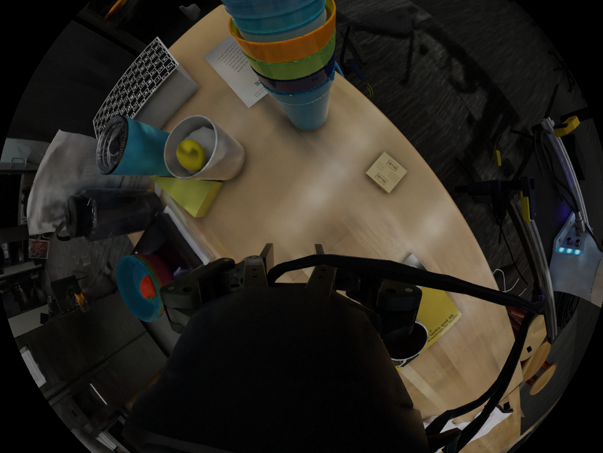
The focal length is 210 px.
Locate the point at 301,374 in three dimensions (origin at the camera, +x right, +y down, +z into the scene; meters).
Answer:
(0.000, 0.023, 0.028)

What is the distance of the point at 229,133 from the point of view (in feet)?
1.166

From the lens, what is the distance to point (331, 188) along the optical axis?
1.123 feet

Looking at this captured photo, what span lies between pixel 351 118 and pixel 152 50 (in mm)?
441

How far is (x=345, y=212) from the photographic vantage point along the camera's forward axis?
343 millimetres

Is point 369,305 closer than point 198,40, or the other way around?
point 369,305

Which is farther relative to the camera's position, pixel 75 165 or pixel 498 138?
pixel 498 138

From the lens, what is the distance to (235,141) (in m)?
0.312

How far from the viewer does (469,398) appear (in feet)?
1.119

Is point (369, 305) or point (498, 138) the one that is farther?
point (498, 138)

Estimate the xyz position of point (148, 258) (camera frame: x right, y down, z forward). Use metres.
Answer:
(-0.258, 0.054, 0.293)

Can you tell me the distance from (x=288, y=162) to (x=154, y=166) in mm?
224

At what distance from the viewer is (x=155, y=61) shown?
10.20 inches

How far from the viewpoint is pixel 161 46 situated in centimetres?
25.4

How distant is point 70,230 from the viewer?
0.198m

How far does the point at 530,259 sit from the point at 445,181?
3.645 ft

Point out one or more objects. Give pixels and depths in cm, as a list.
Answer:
- dark water bottle [135,213]: 31.4 cm
- orange plastic tumbler [311,44]: 11.8 cm
- teal tumbler [140,144]: 22.5 cm
- green plastic tumbler [282,71]: 14.8 cm
- wedge block [197,191]: 33.8 cm
- toy lemon [189,153]: 23.3 cm

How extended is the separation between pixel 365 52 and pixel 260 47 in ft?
5.534
